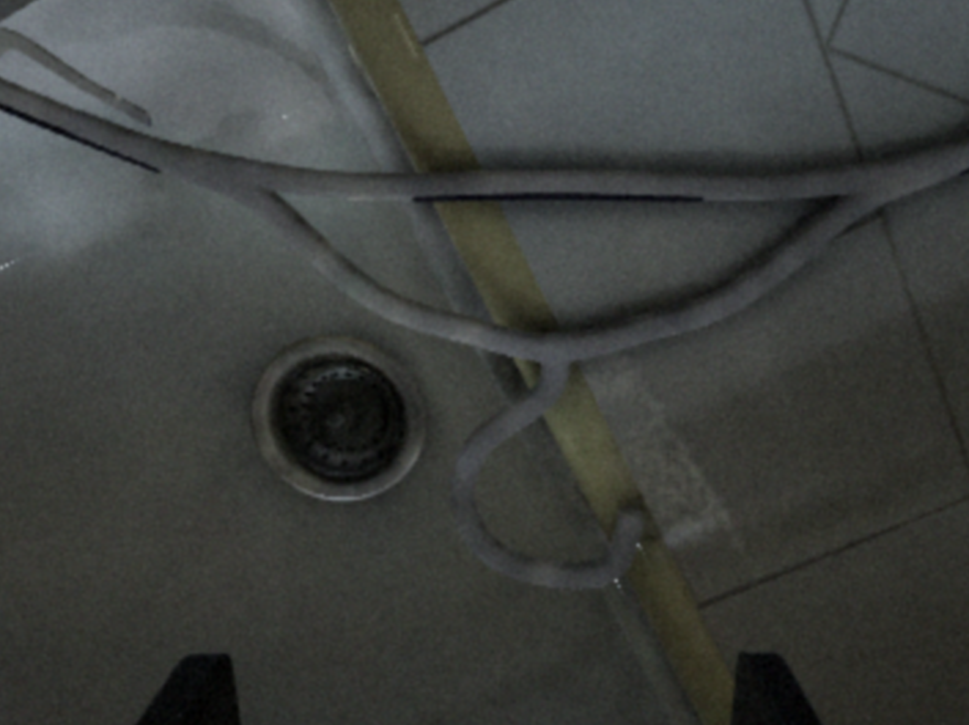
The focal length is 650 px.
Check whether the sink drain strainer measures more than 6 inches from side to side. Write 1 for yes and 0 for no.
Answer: 0
